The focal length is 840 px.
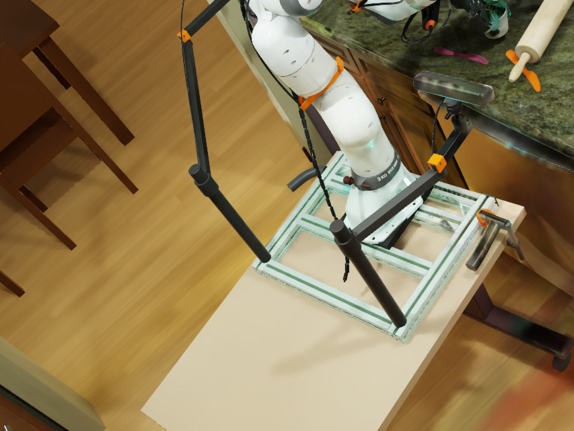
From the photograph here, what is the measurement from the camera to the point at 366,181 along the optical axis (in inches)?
79.97

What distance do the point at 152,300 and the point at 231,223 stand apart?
1.48 meters

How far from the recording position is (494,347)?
2.68 metres

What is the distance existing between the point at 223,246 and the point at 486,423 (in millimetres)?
1368

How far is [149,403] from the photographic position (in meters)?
2.16

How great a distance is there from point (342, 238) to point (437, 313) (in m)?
0.41

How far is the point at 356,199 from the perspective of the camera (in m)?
2.07

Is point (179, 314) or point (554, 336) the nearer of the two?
point (554, 336)

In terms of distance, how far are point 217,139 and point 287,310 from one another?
1893 millimetres

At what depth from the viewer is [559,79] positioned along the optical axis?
1994 mm

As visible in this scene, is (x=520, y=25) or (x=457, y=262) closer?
(x=457, y=262)

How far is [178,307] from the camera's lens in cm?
338.1

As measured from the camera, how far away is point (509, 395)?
2.57 m

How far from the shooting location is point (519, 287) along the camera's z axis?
2770mm

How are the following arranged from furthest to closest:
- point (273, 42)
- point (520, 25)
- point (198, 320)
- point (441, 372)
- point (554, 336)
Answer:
point (198, 320) > point (441, 372) > point (554, 336) > point (520, 25) > point (273, 42)

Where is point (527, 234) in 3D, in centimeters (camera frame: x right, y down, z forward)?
(69.8, 5.4, 245.4)

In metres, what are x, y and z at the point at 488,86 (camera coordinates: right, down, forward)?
(0.381, -0.243, 1.598)
